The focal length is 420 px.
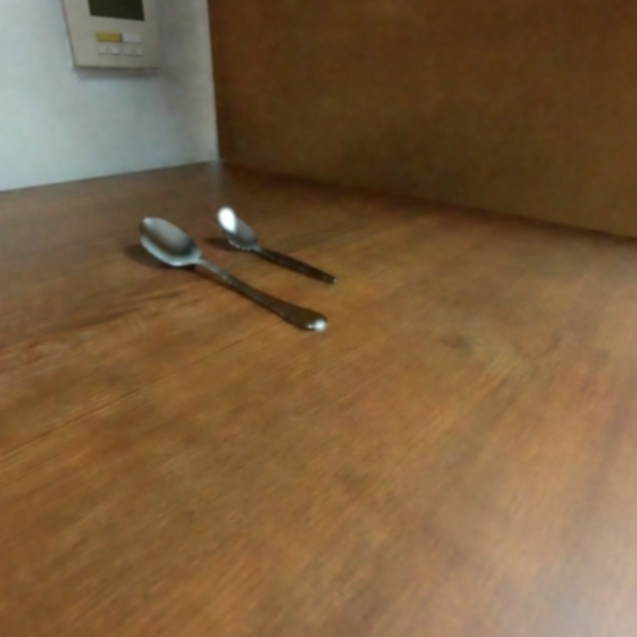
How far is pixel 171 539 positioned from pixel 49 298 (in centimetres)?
20.7

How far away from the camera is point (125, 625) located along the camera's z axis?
4.14 inches

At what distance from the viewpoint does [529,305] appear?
0.300 metres

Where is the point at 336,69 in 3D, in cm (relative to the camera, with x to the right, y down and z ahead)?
(1.8, -32.2, 56.8)

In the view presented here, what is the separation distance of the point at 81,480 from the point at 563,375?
0.750ft

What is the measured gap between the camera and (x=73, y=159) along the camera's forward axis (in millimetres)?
567

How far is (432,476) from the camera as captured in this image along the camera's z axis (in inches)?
6.40

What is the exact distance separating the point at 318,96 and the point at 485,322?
458 mm

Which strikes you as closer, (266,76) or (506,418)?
(506,418)

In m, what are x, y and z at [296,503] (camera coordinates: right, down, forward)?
(-0.009, 0.065, 0.145)

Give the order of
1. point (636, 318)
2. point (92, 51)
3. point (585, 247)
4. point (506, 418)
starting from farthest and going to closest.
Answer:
point (92, 51) → point (585, 247) → point (636, 318) → point (506, 418)

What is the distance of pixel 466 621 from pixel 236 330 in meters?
0.173

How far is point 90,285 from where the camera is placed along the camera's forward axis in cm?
28.4

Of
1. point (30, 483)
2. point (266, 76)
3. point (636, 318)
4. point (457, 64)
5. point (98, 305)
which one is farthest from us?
point (266, 76)

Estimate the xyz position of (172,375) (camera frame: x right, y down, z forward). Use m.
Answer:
(-0.074, 0.029, 0.202)

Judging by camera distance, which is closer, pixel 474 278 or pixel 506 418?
pixel 506 418

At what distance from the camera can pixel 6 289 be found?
0.269 m

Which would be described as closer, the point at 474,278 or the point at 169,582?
the point at 169,582

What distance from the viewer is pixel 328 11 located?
1.791ft

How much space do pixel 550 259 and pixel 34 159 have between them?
0.613 meters

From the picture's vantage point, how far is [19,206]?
44.7cm

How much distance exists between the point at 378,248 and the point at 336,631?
0.311 m

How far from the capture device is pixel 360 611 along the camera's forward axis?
4.60 inches
